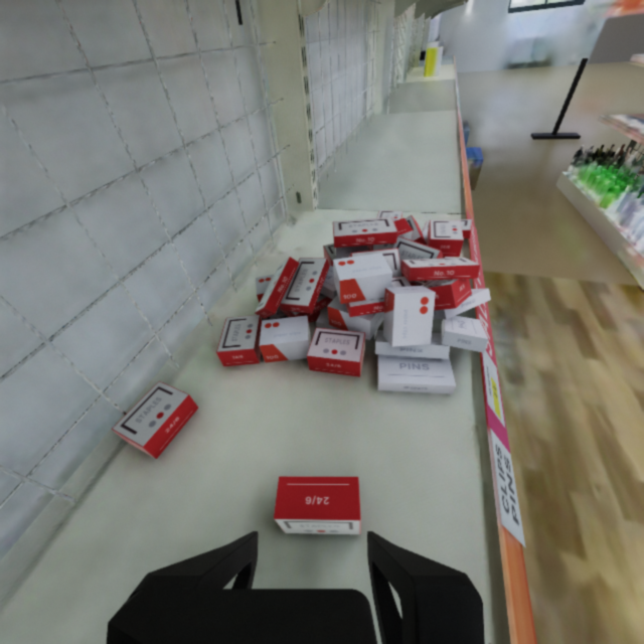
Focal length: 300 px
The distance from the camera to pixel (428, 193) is 23.6 inches.
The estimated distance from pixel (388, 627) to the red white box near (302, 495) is 3.1 inches.
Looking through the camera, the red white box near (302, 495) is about 7.4 inches away.
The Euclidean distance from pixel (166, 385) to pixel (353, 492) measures 7.7 inches.
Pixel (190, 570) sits 3.8 inches from the camera.
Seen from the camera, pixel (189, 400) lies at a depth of 10.7 inches.
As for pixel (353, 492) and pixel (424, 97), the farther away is pixel (424, 97).
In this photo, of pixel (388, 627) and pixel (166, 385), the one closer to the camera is pixel (388, 627).
